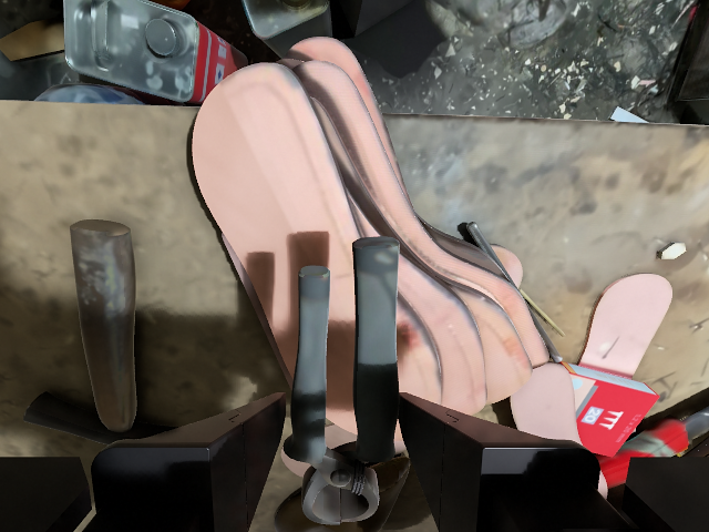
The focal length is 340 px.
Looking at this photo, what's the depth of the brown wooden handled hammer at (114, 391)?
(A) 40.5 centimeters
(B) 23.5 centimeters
(B) 23.5 centimeters

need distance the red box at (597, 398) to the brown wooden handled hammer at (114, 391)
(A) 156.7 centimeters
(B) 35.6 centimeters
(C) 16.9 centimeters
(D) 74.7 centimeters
(B) 35.6 centimeters

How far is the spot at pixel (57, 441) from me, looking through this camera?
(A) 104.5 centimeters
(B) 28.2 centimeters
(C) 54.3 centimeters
(B) 28.2 centimeters

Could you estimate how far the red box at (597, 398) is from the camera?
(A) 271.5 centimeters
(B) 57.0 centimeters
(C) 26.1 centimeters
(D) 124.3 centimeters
(C) 26.1 centimeters

